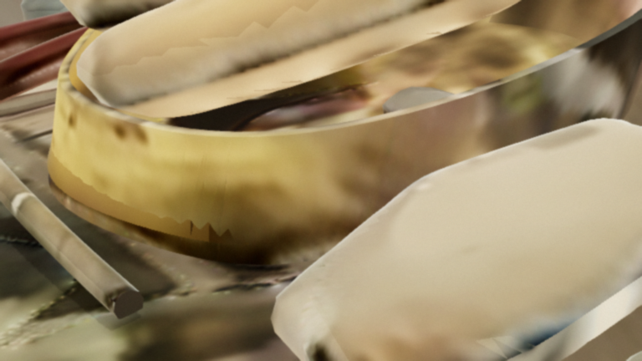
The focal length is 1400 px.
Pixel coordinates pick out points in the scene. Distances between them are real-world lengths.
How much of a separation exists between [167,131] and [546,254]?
140 millimetres

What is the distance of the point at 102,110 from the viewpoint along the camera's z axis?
0.457 metres

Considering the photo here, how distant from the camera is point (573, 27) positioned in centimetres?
53.8

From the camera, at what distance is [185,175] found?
43.1 centimetres

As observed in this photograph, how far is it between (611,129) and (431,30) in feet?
0.266

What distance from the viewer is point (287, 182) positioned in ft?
1.368

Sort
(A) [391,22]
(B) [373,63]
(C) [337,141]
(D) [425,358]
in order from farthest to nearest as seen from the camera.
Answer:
1. (B) [373,63]
2. (A) [391,22]
3. (C) [337,141]
4. (D) [425,358]

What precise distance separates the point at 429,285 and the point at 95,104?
169mm

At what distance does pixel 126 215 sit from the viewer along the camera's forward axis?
45.4cm

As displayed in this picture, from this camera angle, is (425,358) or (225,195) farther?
(225,195)

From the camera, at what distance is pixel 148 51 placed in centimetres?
45.1

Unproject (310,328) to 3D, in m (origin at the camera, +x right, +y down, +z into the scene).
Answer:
(-0.002, 0.035, 0.334)

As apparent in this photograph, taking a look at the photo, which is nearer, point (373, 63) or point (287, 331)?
point (287, 331)

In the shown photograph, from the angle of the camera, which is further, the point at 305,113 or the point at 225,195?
the point at 305,113

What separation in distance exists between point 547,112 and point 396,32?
0.185ft

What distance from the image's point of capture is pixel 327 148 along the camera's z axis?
1.354ft

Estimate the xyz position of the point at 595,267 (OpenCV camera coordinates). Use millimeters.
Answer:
(67, 21, 341)

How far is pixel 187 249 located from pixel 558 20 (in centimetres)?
19.1

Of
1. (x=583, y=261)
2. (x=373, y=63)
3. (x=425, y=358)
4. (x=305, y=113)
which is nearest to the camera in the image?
(x=425, y=358)

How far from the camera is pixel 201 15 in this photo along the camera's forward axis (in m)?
0.453

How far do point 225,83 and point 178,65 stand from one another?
17 millimetres

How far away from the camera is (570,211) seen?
359 millimetres

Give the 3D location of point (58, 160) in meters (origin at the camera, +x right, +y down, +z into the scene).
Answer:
(-0.092, -0.007, 0.492)
